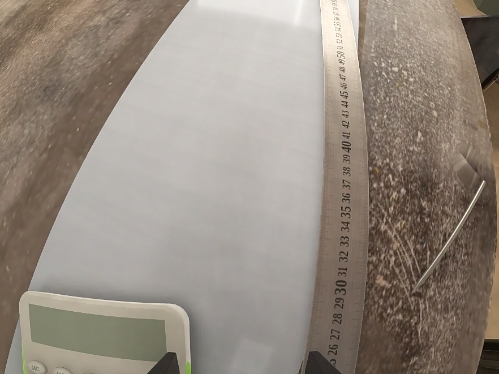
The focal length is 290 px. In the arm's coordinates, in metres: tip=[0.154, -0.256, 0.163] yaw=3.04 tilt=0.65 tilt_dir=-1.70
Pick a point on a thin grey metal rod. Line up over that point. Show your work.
Thin grey metal rod: at (442, 253)
Going straight down, the gripper lands at: (237, 337)
Gap right in the picture ~ 0.150 m
Gap up in the picture ~ 0.041 m
Picture right, in the arm's axes = (cos(yaw), sin(yaw)) = (cos(3.04), sin(3.04)) = (-0.995, 0.101)
Picture up, in the arm's axes = (-sin(yaw), cos(yaw)) = (-0.101, -0.995)
Move = gap right * picture right + gap up * picture up = 0.150 * (-0.995, 0.101) + 0.041 * (-0.101, -0.995) = (-0.153, -0.026) m
New position = tip + move = (0.154, -0.256) + (-0.153, -0.026) = (0.001, -0.282) m
Distance to move = sqrt((-0.153)**2 + (-0.026)**2) = 0.155 m
Lined up to begin with (within 0.02 m)? 0.155 >= 0.02, so no
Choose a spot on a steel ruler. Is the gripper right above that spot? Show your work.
Steel ruler: at (347, 181)
Going straight down, the gripper lands at: (237, 337)
Gap right in the picture ~ 0.076 m
Gap up in the picture ~ 0.100 m
Picture right, in the arm's axes = (cos(yaw), sin(yaw)) = (cos(3.04), sin(3.04)) = (-0.995, 0.101)
Picture up, in the arm's axes = (-sin(yaw), cos(yaw)) = (-0.101, -0.995)
Move = gap right * picture right + gap up * picture up = 0.076 * (-0.995, 0.101) + 0.100 * (-0.101, -0.995) = (-0.086, -0.092) m
New position = tip + move = (0.154, -0.256) + (-0.086, -0.092) = (0.068, -0.348) m
Distance to move = sqrt((-0.086)**2 + (-0.092)**2) = 0.126 m
Lined up (within 0.02 m)? 0.126 >= 0.02, so no
